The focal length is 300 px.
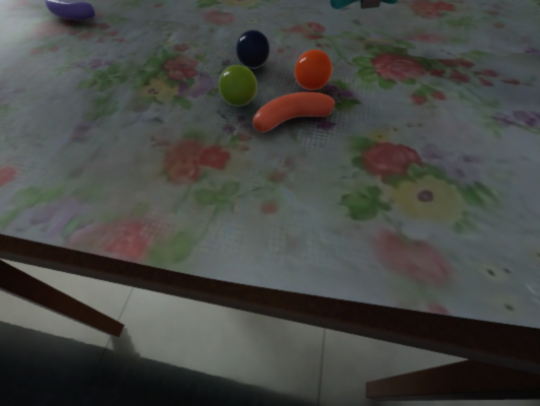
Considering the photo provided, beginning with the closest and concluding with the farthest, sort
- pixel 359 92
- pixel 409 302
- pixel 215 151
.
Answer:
pixel 409 302, pixel 215 151, pixel 359 92

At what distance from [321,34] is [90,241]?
1.014ft

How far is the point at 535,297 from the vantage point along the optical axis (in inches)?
6.13

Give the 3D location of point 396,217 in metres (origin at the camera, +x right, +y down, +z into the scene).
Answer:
(0.082, 0.010, 0.196)

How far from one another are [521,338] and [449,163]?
4.59 inches

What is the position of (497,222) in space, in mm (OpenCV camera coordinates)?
(145, 13, 194)

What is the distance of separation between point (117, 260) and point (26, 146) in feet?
0.43

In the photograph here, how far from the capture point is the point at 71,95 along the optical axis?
0.886 ft

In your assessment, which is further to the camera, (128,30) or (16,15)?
(16,15)

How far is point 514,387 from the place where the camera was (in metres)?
0.30

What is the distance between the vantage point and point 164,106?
26.4 cm

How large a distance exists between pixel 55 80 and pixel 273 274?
0.29m

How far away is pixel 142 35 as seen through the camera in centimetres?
33.5

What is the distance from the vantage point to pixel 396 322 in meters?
0.18

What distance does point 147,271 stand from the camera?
0.19 metres

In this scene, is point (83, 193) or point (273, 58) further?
point (273, 58)

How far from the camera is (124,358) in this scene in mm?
808

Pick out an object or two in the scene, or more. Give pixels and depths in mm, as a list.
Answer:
- orange ball [315, 71]: 248 mm
- dark blue ball [258, 44]: 268 mm
- green ball [232, 82]: 235 mm
